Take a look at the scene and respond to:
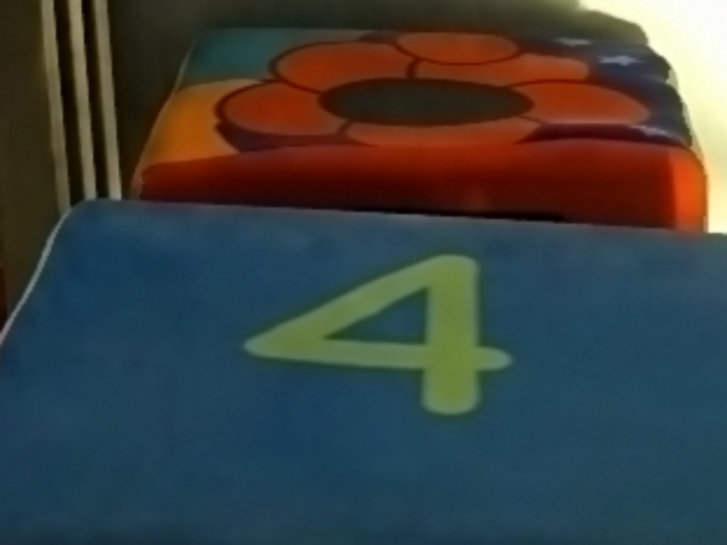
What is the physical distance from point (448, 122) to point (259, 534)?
13.0 centimetres

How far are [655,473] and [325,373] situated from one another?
0.033 m

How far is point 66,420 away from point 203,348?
0.018 m

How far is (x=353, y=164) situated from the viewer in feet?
0.837

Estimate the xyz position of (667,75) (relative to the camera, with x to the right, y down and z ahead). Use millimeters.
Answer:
(47, -31, 308)

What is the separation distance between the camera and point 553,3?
0.331 meters

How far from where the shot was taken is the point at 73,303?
192 millimetres

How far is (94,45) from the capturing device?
32.4 centimetres

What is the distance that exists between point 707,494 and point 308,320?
46mm

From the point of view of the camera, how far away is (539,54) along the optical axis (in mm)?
313

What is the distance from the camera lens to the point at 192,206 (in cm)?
21.9

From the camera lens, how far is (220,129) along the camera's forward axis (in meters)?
0.271

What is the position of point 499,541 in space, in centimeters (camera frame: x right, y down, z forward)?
(1.0, 2.0, 15.2)

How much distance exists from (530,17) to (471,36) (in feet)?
0.044

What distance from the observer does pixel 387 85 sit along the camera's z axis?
11.57 inches

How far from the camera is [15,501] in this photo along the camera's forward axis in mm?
157

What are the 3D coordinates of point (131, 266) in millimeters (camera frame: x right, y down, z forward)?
(-23, -1, 200)

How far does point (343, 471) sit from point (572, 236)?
0.060 metres
